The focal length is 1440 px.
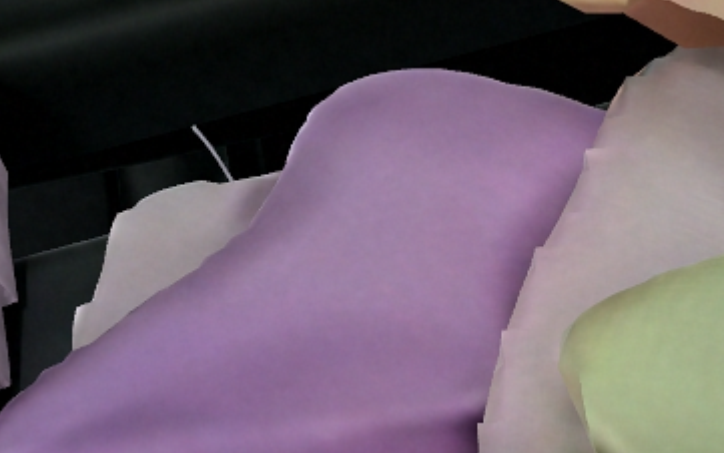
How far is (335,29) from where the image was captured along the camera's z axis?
30.2 cm

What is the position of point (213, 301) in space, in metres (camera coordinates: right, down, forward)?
(-0.020, 0.010, 0.193)

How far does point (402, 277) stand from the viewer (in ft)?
0.632

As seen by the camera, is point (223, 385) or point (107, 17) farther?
point (107, 17)

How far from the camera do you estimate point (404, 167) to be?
0.205 metres

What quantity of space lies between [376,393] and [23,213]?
43.6 cm

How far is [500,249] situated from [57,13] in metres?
0.138

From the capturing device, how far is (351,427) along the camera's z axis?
17.6cm

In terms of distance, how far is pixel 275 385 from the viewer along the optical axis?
181 millimetres

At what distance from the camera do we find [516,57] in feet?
1.041

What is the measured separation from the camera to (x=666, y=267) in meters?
0.184

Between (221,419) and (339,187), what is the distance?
0.138 feet

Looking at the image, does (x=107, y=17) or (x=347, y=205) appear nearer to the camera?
(x=347, y=205)

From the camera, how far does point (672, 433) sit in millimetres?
147

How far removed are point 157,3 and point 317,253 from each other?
0.116m

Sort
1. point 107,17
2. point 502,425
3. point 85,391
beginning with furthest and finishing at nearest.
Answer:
point 107,17 > point 85,391 > point 502,425

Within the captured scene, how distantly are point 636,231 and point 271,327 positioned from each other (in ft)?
0.163

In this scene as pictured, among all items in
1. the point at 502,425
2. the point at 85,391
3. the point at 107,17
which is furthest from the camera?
the point at 107,17

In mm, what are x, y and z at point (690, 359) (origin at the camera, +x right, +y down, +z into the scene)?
(34, 14, 150)

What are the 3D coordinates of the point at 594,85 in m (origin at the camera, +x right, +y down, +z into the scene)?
(0.063, -0.038, 0.389)

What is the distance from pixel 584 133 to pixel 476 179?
2.0 cm

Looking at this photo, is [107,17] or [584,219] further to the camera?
[107,17]

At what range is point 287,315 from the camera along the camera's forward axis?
0.622 ft
